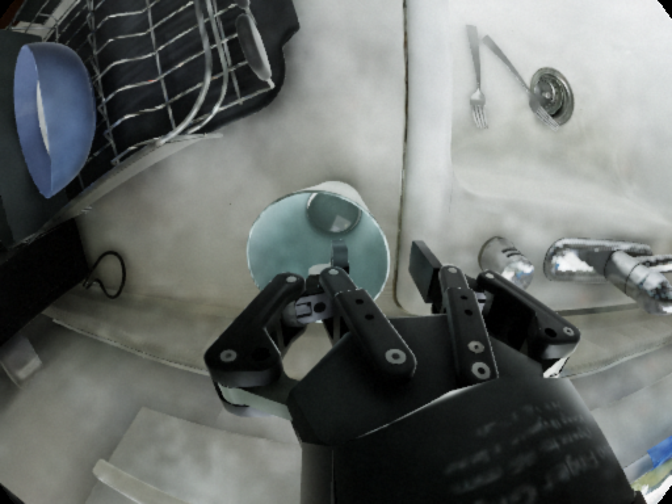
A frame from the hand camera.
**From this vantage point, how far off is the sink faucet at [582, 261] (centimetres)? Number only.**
25.5

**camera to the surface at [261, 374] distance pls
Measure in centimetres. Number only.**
7.2

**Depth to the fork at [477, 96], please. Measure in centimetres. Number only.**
36.8

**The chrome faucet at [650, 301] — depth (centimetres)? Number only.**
16.8

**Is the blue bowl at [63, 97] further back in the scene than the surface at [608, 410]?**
no

